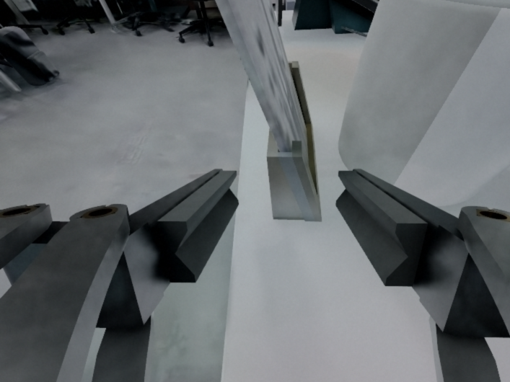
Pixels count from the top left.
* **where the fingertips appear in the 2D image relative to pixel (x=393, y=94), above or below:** below
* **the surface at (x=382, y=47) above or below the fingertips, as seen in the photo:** above
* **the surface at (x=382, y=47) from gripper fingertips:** 0.083 metres
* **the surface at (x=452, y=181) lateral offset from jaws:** right 0.093 metres
